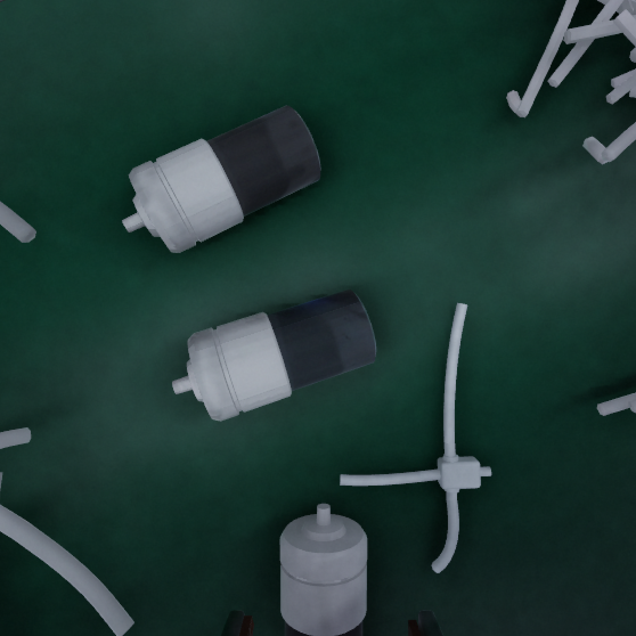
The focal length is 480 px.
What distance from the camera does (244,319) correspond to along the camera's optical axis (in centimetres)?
14.1

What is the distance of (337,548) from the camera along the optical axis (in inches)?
5.54

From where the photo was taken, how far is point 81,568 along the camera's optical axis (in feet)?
0.40

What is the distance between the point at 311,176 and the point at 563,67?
79 mm

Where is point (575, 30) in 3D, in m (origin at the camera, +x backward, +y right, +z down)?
(-0.126, 0.070, -0.078)

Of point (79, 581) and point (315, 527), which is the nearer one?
point (79, 581)

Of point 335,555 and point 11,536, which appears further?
point 335,555

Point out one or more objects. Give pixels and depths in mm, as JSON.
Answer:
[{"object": "white tube connector", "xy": [466, 473], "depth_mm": 157}, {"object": "white-capped cylinder", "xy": [228, 374], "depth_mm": 131}]

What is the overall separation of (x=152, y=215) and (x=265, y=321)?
0.04 metres

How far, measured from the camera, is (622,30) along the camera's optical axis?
122 millimetres

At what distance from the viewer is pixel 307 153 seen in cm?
13.8

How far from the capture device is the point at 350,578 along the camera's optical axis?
0.14 m

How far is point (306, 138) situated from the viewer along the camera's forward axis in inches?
5.36

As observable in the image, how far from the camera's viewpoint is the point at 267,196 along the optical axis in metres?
0.14

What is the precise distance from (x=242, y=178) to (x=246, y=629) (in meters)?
0.12

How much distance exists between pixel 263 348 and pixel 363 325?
29mm

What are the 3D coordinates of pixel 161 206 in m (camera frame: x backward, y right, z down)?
(-0.129, -0.042, -0.030)

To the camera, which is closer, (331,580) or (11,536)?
(11,536)
